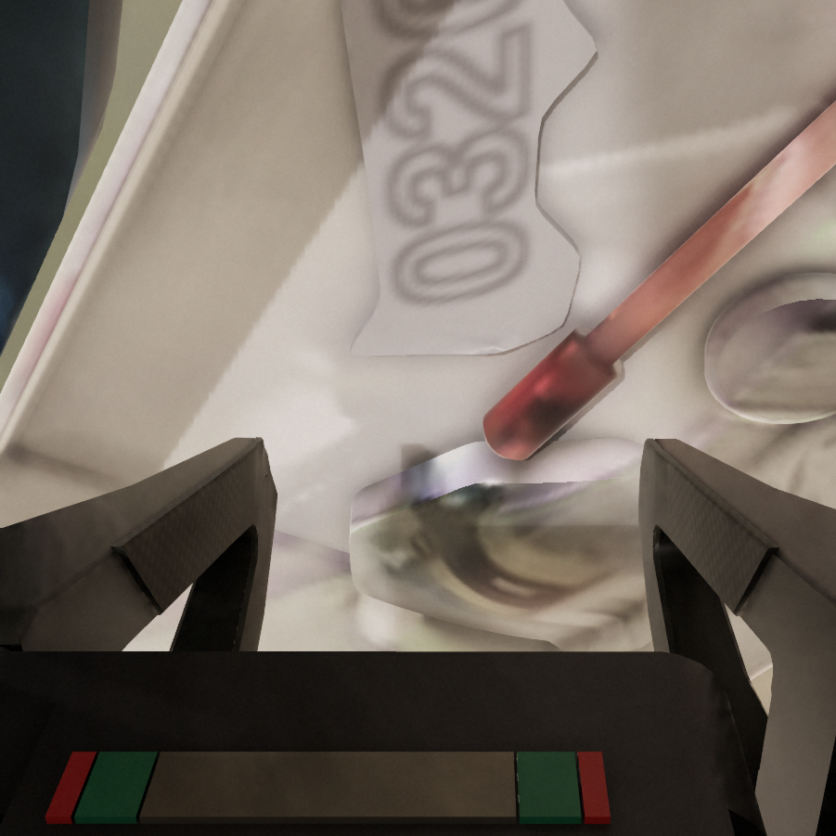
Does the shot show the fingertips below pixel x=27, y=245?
Yep.
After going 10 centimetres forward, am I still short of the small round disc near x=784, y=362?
nope
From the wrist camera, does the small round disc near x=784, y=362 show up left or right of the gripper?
Right, as far as I can tell.
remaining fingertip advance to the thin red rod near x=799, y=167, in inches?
1.9 inches along the approach axis.
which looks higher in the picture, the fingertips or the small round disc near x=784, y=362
In the picture, the small round disc near x=784, y=362 appears higher than the fingertips.
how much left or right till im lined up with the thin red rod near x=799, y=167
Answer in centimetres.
It's 5.8 centimetres right.
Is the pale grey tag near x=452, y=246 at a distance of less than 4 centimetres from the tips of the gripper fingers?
nope
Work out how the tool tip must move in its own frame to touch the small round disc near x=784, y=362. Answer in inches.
Move 2.6 inches right, 0.6 inches down and 2.6 inches forward.
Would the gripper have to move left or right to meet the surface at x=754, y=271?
Should be right.
